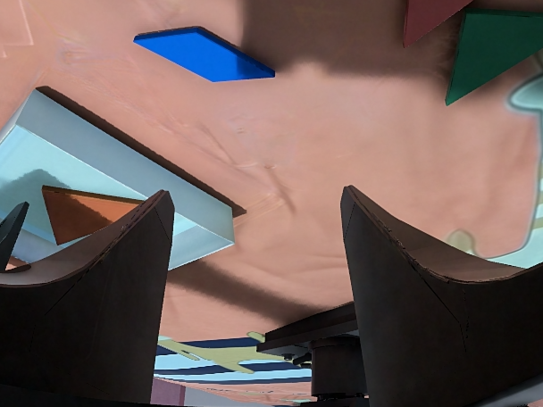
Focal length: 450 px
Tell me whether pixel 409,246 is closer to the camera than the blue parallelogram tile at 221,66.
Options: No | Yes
Yes
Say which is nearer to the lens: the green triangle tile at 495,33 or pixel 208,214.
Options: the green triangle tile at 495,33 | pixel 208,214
the green triangle tile at 495,33
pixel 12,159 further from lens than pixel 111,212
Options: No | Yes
No
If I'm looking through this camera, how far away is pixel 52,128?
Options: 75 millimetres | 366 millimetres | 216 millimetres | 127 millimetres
216 millimetres
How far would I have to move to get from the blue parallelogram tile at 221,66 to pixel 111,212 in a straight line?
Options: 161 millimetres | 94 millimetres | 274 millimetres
161 millimetres
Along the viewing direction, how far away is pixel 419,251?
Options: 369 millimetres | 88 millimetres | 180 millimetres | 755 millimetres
88 millimetres
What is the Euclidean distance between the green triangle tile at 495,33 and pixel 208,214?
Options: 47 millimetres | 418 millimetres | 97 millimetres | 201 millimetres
201 millimetres
